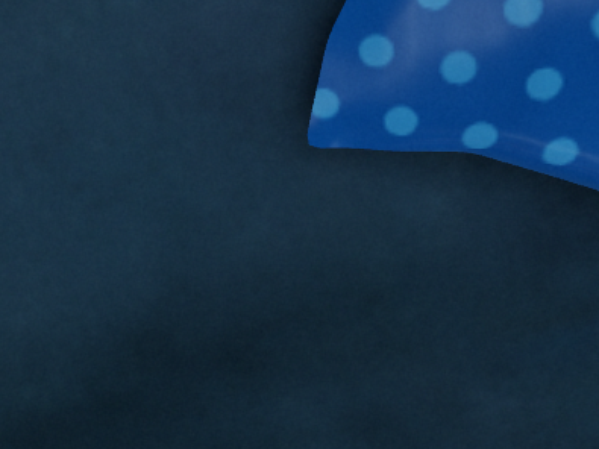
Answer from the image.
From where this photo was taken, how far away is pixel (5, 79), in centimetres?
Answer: 12.4 centimetres
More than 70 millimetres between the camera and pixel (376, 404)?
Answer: yes
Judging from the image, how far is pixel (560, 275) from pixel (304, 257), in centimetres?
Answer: 4.3 centimetres
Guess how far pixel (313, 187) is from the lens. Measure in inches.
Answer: 5.2 inches
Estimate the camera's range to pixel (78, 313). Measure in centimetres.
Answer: 13.9 centimetres
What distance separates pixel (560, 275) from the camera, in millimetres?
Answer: 141 millimetres
